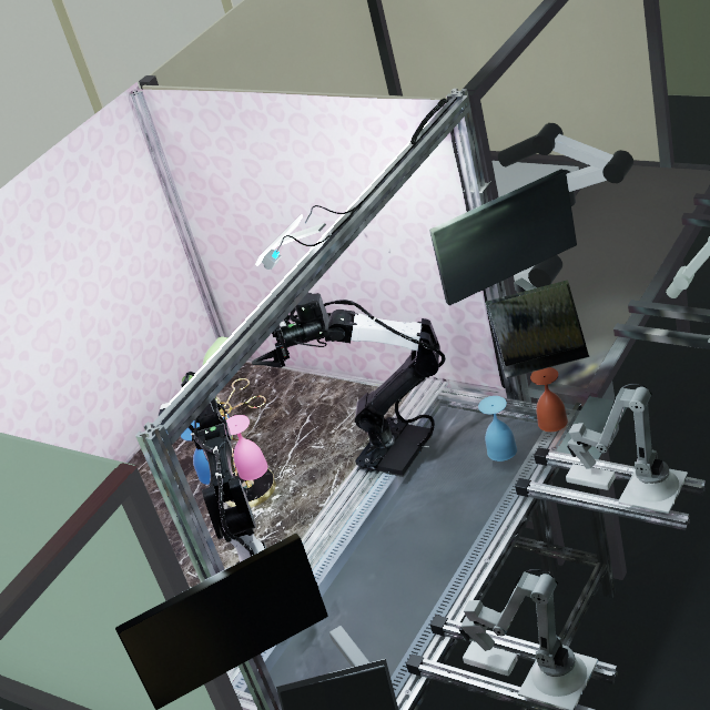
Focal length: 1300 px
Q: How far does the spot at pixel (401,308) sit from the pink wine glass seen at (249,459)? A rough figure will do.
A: 0.7 m
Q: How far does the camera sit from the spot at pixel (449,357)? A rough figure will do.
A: 3.8 m
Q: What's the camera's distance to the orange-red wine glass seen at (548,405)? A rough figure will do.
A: 3.5 m
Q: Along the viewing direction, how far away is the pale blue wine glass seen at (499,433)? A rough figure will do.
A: 3.5 m
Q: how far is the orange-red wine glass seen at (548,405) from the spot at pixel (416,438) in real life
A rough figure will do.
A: 0.4 m
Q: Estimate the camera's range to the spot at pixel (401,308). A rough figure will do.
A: 3.8 m
